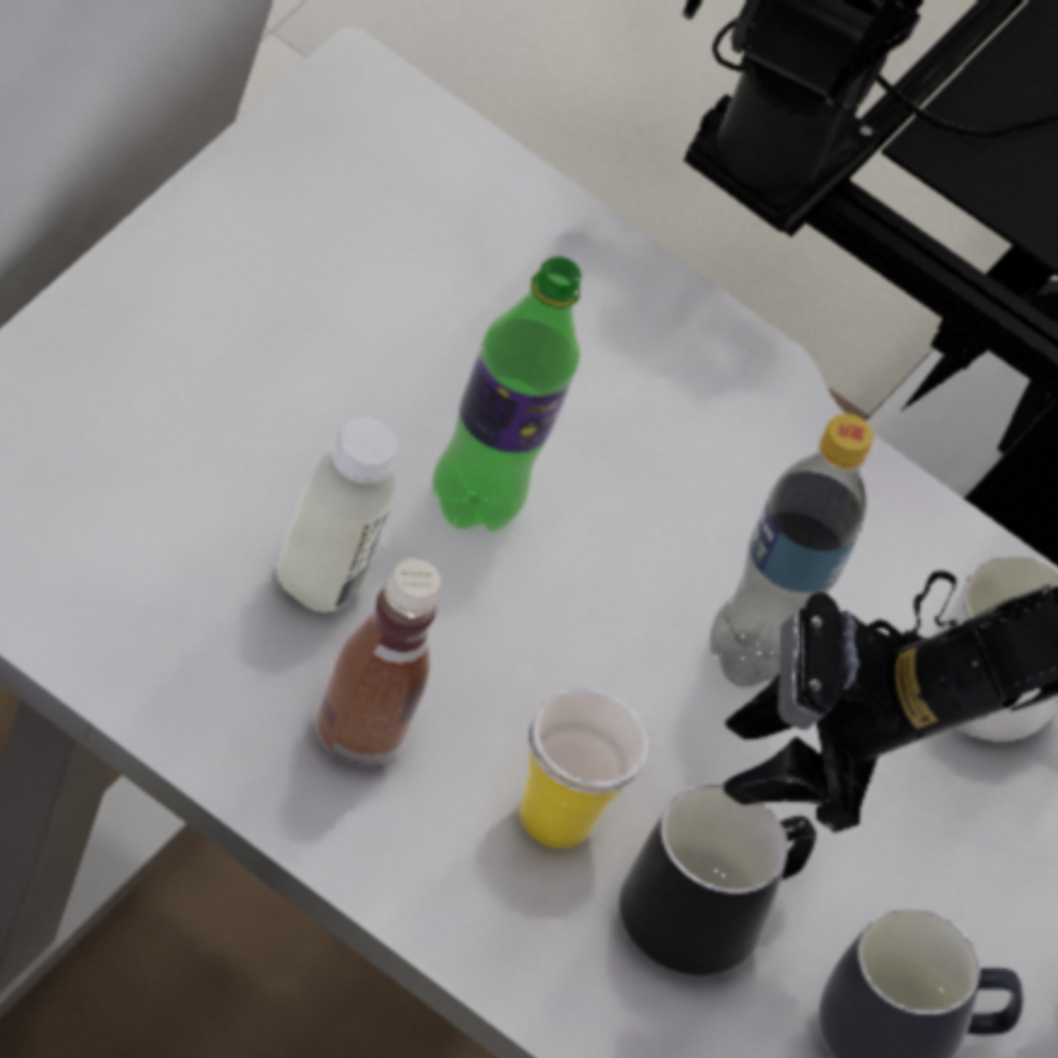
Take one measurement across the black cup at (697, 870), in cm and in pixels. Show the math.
Real span ≈ 9.1 cm
Edge pixels: (645, 840), (770, 913)
Span in the image = √((770 - 645)² + (913 - 840)²) = 145 px
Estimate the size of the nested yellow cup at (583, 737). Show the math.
Real span ≈ 7.2 cm
Edge pixels: (534, 737), (646, 737)
Span in the image = 646 - 534 = 112 px
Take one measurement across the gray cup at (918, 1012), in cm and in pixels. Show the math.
Real span ≈ 9.5 cm
Edge pixels: (845, 951), (961, 1047)
Span in the image = √((961 - 845)² + (1047 - 951)²) = 151 px
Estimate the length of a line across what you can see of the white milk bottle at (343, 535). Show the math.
Real span ≈ 5.6 cm
Edge pixels: (294, 518), (376, 548)
Span in the image = √((376 - 294)² + (548 - 518)²) = 87 px
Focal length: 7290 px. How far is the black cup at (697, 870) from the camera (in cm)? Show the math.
Distance = focal length · real span / span in the image = 7290 · 9.1 / 145 = 457.5 cm
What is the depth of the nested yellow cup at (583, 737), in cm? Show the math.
Distance = focal length · real span / span in the image = 7290 · 7.2 / 112 = 468.6 cm
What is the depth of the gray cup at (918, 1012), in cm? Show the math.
Distance = focal length · real span / span in the image = 7290 · 9.5 / 151 = 458.6 cm
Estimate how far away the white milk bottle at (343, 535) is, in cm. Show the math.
Distance = focal length · real span / span in the image = 7290 · 5.6 / 87 = 469.2 cm
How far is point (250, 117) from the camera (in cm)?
489.0
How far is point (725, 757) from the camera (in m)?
4.67
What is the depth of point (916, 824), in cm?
467.1
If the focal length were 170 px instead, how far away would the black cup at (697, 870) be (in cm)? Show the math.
Distance = focal length · real span / span in the image = 170 · 9.1 / 145 = 10.7 cm
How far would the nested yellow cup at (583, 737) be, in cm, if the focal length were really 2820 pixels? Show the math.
Distance = focal length · real span / span in the image = 2820 · 7.2 / 112 = 181.3 cm
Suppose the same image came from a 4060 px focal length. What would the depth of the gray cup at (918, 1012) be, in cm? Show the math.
Distance = focal length · real span / span in the image = 4060 · 9.5 / 151 = 255.4 cm
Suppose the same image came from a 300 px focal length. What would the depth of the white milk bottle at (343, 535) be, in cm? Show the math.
Distance = focal length · real span / span in the image = 300 · 5.6 / 87 = 19.3 cm
